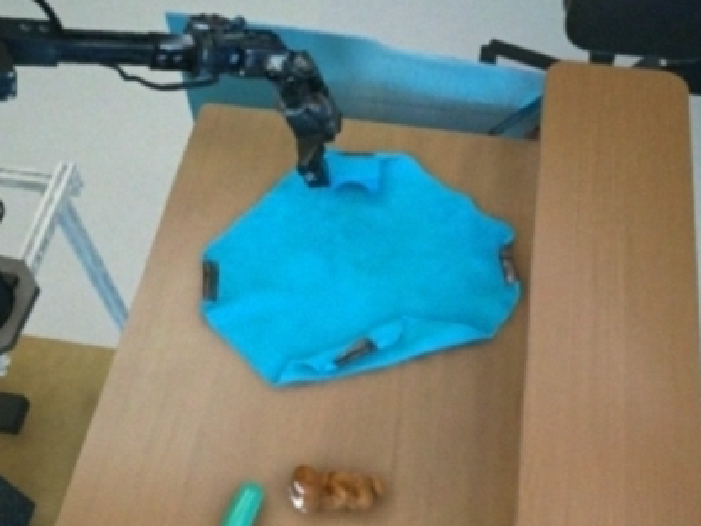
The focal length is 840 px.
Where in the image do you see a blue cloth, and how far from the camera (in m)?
(427, 241), 0.916 m

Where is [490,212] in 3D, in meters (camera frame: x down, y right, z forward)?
(-0.056, 0.156, 0.938)

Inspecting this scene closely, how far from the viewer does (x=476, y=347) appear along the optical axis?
0.853m

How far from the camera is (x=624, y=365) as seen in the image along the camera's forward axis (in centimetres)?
69.7

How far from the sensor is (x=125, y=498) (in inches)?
30.67

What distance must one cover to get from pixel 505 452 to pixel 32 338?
98.5cm

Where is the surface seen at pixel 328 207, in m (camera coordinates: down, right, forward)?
(-0.062, -0.025, 0.942)

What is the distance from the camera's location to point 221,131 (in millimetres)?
1007

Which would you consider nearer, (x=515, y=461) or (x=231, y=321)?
(x=515, y=461)

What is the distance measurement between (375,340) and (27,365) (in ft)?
2.784

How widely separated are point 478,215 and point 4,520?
82.5 cm

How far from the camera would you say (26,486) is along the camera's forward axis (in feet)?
4.406

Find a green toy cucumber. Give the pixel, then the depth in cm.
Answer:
[251,494], 75.2 cm

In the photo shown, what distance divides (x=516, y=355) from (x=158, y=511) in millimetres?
377

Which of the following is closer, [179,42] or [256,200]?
[179,42]

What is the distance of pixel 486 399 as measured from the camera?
0.823 m

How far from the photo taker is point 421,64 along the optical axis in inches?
39.55

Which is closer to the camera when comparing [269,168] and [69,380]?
[269,168]

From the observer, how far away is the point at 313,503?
0.750 m
